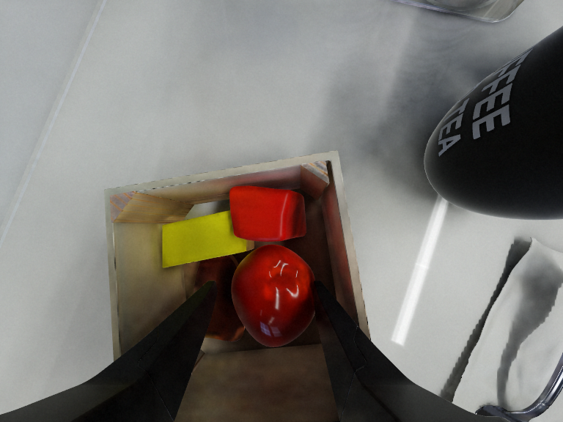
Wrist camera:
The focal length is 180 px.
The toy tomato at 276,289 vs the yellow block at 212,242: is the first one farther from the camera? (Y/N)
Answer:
N
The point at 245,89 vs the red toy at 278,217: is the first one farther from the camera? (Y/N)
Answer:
Y
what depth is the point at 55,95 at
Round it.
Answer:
Around 19cm.
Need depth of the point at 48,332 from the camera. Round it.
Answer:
Depth: 17cm.
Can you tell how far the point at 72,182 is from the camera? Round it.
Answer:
The point at 72,182 sits about 18cm away.
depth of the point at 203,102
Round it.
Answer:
Depth: 17cm.
